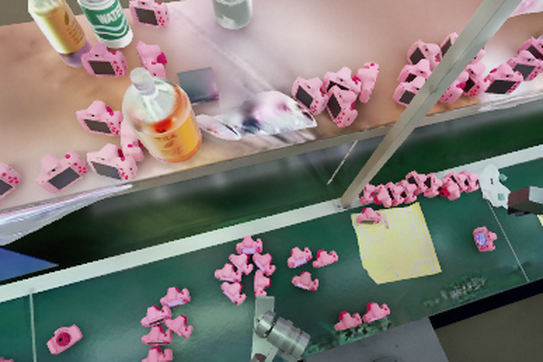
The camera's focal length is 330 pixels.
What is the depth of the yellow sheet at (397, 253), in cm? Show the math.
True span ~ 23.8 cm
Edges: (387, 209), (404, 279)
Span in the image = sqrt((404 - 387)**2 + (279 - 209)**2) = 72 px
Depth = focal length * true span / span in the image = 330 * 23.8 / 72 = 109.1 cm
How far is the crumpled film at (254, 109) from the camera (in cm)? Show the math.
True span ~ 7.9 cm
Edges: (252, 96), (259, 134)
Span in the image = sqrt((259 - 252)**2 + (134 - 96)**2) = 39 px
Depth = focal length * true span / span in the image = 330 * 7.9 / 39 = 66.8 cm
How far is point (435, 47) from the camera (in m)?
0.718
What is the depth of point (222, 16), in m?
0.720
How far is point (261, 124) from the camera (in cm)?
66.0
